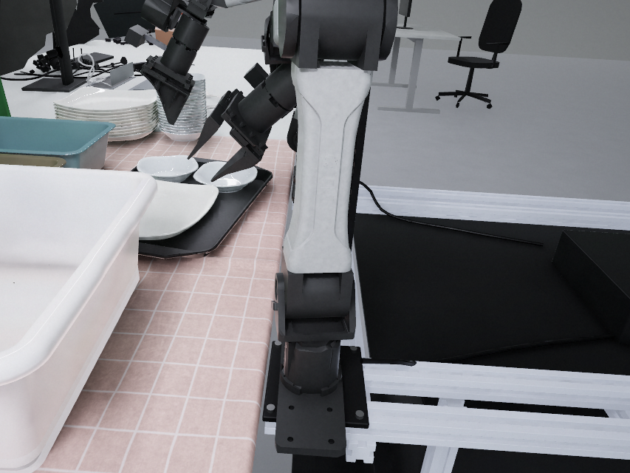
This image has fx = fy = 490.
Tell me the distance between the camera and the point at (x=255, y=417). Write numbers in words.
Five hundred millimetres.
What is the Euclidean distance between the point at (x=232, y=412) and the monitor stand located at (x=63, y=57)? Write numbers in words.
One thousand seven hundred five millimetres.
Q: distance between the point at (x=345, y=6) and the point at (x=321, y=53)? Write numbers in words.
Forty millimetres.
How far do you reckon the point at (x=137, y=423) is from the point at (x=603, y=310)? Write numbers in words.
Six hundred seventy-four millimetres.
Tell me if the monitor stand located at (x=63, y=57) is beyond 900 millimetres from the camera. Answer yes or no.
Yes.
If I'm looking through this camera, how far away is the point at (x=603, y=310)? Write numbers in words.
Seven hundred fifty-eight millimetres.
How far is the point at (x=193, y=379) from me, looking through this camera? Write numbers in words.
Five hundred thirty-eight millimetres.
